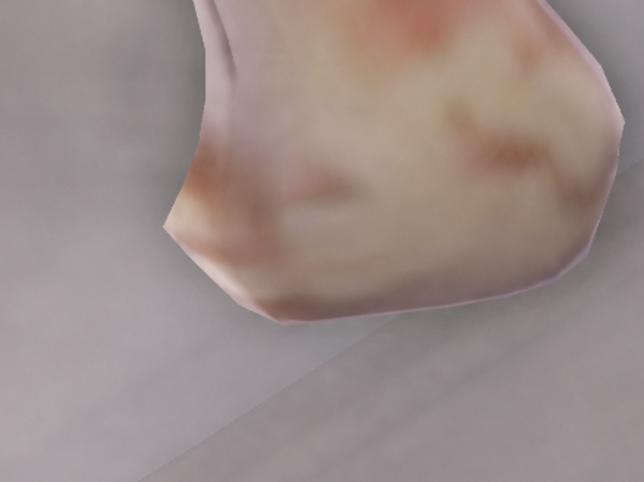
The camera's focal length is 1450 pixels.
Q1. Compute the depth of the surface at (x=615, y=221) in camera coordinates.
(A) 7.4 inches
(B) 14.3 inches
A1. (A)

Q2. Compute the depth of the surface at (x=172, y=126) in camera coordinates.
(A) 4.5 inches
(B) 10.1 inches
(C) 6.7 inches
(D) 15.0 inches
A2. (C)

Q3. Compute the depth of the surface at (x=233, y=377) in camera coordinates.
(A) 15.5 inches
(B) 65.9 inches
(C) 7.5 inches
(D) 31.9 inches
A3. (C)

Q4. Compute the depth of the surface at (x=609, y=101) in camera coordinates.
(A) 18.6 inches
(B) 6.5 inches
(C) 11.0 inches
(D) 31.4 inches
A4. (B)

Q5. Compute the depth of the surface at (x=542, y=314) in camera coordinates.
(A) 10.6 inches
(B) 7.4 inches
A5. (B)

